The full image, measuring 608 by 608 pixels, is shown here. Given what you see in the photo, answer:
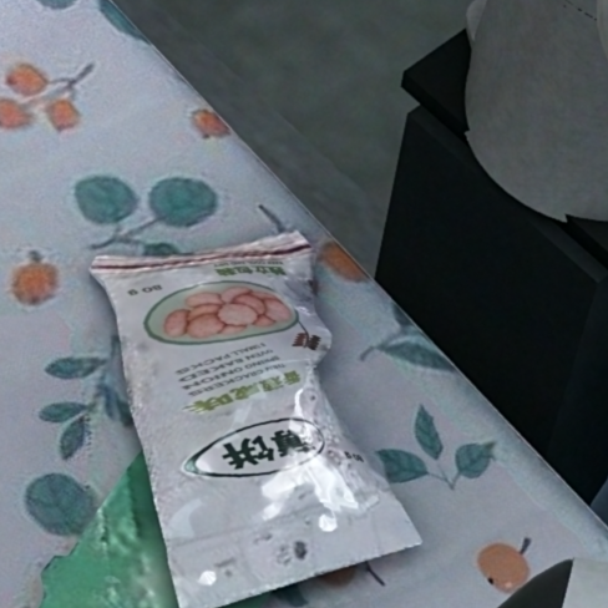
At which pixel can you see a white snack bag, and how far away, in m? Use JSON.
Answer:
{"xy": [252, 385], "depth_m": 1.531}

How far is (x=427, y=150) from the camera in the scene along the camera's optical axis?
170.5 centimetres

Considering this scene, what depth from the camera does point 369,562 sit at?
1.543 meters

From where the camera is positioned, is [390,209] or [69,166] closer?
[69,166]

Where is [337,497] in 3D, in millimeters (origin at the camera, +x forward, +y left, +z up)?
(1513, -15, -91)

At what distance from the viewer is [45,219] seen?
163.7cm

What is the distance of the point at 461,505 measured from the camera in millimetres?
1566

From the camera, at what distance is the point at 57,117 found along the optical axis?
5.493 ft

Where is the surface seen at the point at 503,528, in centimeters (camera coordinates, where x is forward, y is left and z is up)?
(156.1, -9.6, -10.8)

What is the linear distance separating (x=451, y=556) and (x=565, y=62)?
25.0 cm

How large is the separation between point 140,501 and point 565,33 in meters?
0.308

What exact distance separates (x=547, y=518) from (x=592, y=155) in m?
0.191

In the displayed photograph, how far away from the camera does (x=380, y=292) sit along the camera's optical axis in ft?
5.354

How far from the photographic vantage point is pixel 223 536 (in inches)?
59.22

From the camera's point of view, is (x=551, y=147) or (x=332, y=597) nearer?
(x=332, y=597)

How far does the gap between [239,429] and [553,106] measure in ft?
0.789

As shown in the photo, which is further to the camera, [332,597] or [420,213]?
[420,213]

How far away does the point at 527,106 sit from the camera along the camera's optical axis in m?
1.630
